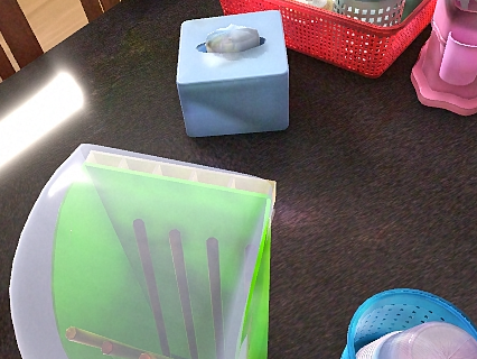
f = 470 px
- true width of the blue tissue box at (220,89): 13.2 centimetres.
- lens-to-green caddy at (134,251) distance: 18.6 centimetres.
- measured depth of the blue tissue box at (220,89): 55.8 centimetres.
